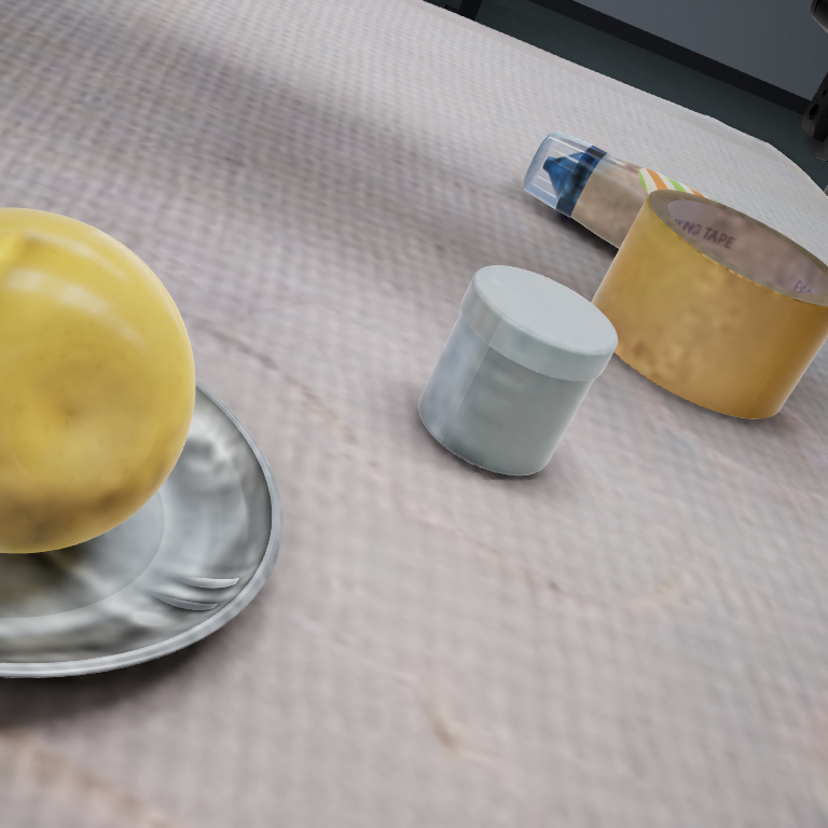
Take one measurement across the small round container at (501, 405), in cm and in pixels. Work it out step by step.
True size ≈ 4.6 cm
Edge pixels: (432, 370), (562, 436)
Size in pixels = √((562 - 432)² + (436 - 370)²) = 146 px
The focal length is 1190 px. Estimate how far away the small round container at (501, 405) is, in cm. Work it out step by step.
Distance = focal length × true size / size in pixels = 1190 × 4.6 / 146 = 37.5 cm
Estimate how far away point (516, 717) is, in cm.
28.7
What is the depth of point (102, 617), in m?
0.257
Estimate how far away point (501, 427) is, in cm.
36.7
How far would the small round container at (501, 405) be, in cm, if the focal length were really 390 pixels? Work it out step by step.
Distance = focal length × true size / size in pixels = 390 × 4.6 / 146 = 12.3 cm
